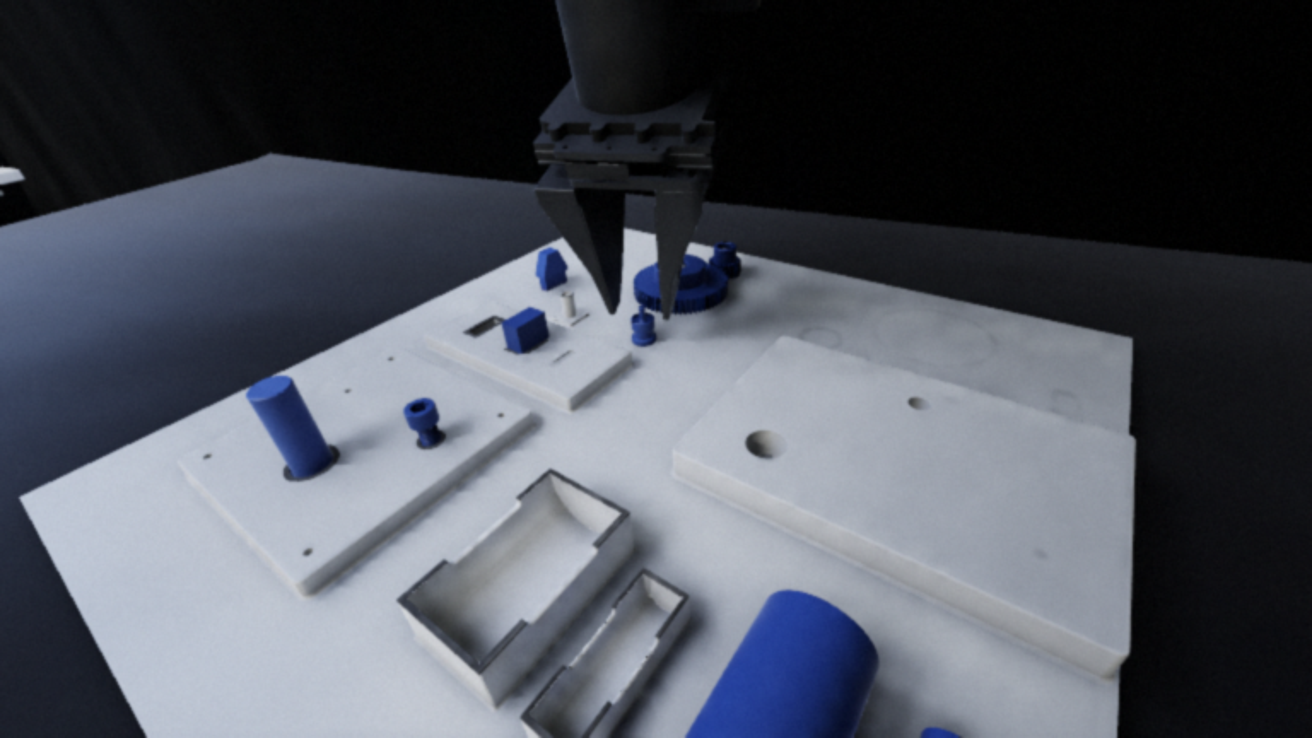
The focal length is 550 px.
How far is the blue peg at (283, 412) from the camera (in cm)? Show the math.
Physical size ≈ 4.3 cm
Endpoints: (264, 379), (319, 471)
Size in the image = √((319 - 264)² + (471 - 379)²) = 107 px
Distance = focal length × physical size / size in the image = 550 × 4.3 / 107 = 22.1 cm
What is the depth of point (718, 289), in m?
0.345
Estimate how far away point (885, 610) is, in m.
0.175
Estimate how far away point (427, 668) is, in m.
0.168
